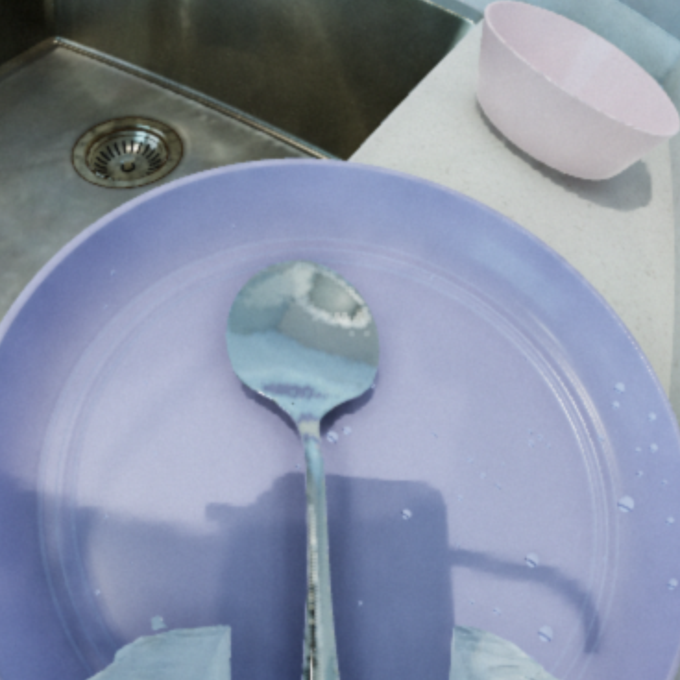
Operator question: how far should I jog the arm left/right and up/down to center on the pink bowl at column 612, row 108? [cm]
Right: 17.1 centimeters; up: 22.2 centimeters.

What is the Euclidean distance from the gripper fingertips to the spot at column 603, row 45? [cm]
Around 33.9 centimeters.

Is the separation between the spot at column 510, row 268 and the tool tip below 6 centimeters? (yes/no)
No.

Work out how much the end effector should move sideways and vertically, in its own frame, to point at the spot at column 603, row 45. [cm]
Right: 16.6 centimeters; up: 25.8 centimeters.

